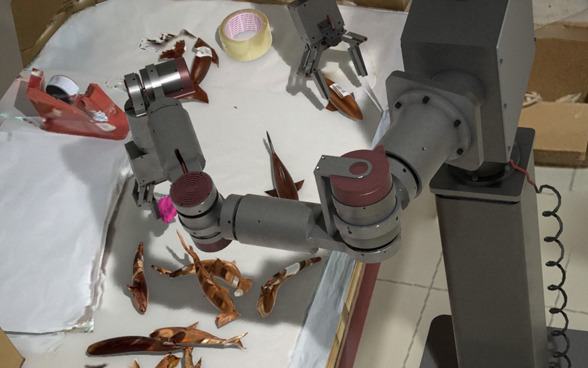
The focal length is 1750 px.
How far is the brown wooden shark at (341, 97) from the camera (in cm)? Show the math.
Real span ≈ 4.9 cm
Edge pixels: (333, 111), (346, 90)
Span in the image = √((346 - 333)² + (111 - 90)²) = 25 px
Depth = focal length × real span / span in the image = 1750 × 4.9 / 25 = 343.0 cm
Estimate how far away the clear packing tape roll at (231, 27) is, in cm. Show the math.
Real span ≈ 10.3 cm
Edge pixels: (221, 41), (269, 28)
Span in the image = √((269 - 221)² + (41 - 28)²) = 50 px
Depth = focal length × real span / span in the image = 1750 × 10.3 / 50 = 360.5 cm
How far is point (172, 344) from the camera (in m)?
3.110
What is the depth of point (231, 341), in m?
3.099
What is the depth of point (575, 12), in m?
4.599
